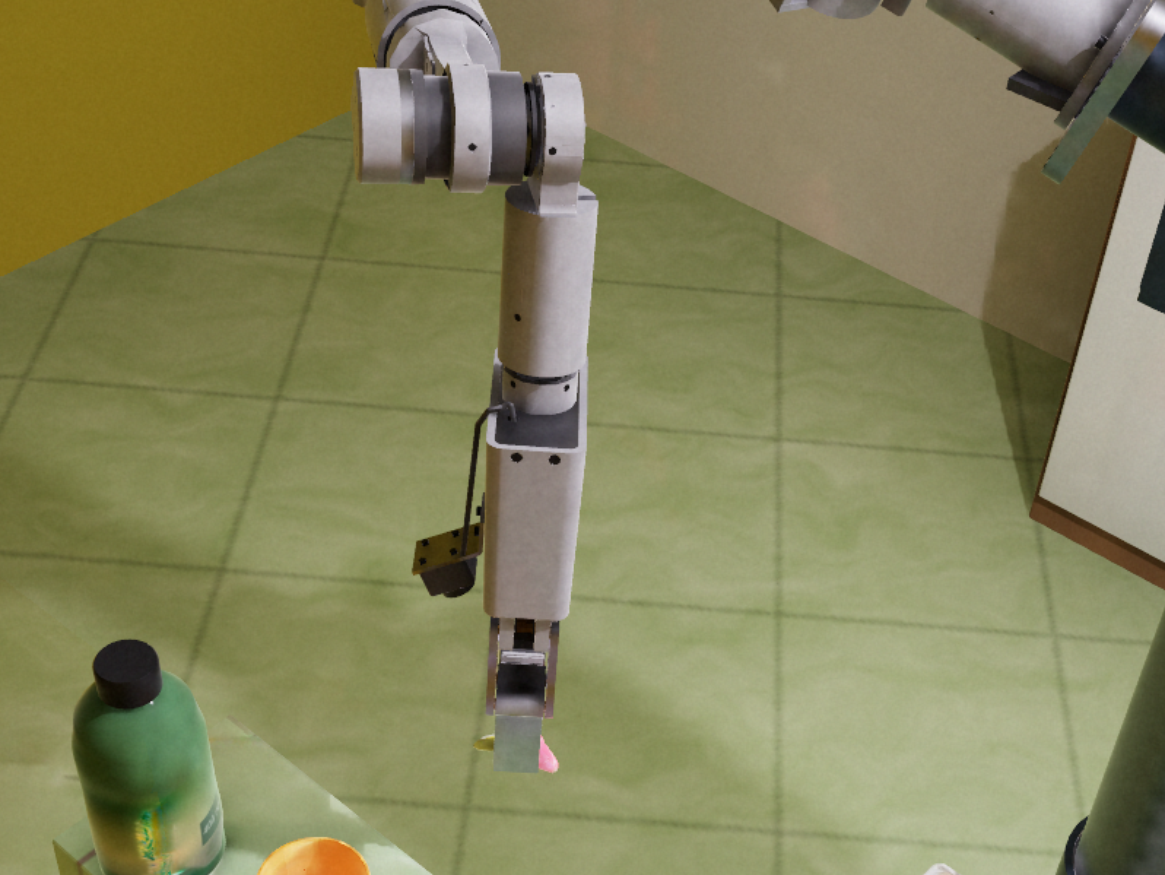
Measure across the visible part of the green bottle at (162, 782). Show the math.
Real size ≈ 6.5 cm
Endpoints: (83, 798), (214, 773)
Size in pixels = √((214 - 83)² + (798 - 773)²) = 133 px
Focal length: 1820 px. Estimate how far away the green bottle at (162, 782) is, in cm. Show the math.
Distance from the camera = focal length × real size / size in pixels = 1820 × 6.5 / 133 = 88.9 cm
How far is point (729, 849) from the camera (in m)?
2.60
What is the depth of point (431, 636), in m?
2.87
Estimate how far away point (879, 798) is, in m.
2.69
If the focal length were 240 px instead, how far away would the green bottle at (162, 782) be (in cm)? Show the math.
Distance from the camera = focal length × real size / size in pixels = 240 × 6.5 / 133 = 11.7 cm
